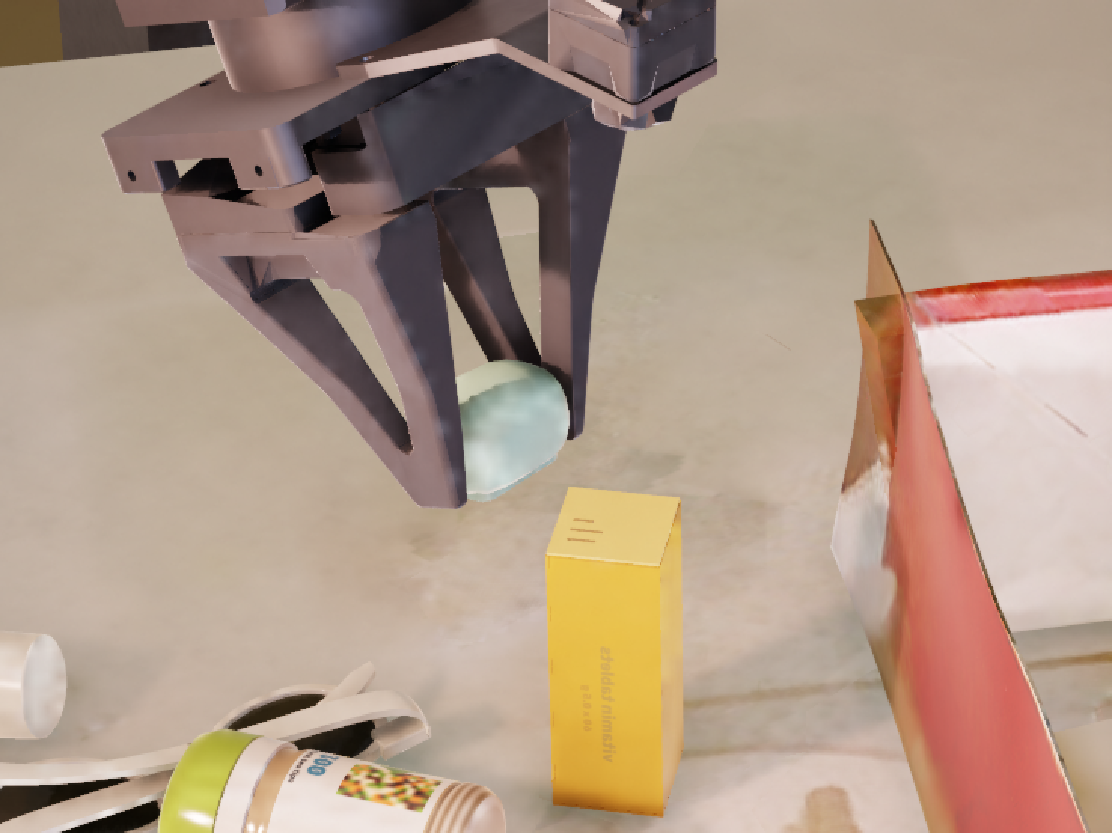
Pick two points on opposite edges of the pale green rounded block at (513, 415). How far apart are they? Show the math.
Actual span ≈ 2.7 cm
Edge pixels: (508, 360), (521, 481)
Span in the image = √((521 - 508)² + (481 - 360)²) = 122 px
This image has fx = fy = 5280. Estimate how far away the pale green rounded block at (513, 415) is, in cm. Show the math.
Depth = focal length · actual span / span in the image = 5280 · 2.7 / 122 = 116.9 cm
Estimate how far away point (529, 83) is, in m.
1.126
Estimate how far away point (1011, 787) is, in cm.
120.7
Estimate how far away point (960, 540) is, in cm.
123.9
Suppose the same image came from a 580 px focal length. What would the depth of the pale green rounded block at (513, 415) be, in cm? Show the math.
Depth = focal length · actual span / span in the image = 580 · 2.7 / 122 = 12.8 cm
